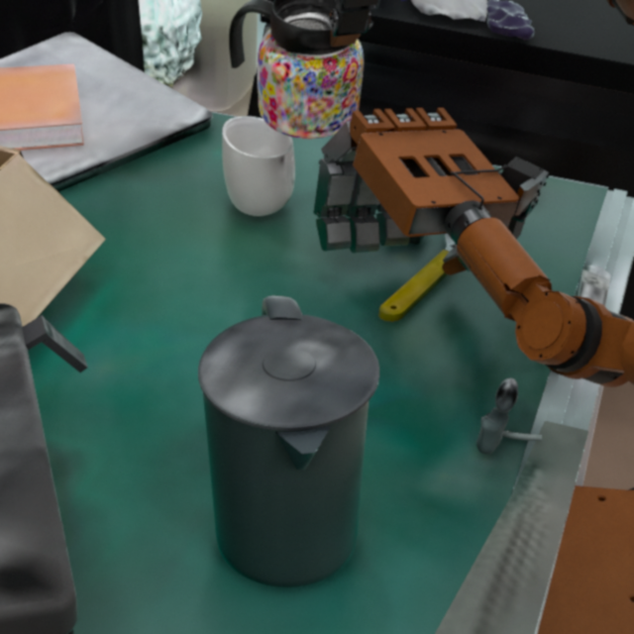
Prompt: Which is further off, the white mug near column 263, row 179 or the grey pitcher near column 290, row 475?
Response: white mug

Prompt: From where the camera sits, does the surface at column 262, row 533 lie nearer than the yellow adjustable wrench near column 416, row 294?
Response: yes

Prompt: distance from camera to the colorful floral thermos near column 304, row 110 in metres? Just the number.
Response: 1.48

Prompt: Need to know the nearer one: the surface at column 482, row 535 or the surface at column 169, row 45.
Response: surface at column 482, row 535

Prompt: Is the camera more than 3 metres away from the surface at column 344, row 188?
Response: no

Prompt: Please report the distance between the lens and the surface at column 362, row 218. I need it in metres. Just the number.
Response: 1.50

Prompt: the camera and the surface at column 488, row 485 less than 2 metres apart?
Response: yes

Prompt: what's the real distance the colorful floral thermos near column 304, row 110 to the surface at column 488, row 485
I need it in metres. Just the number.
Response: 0.46

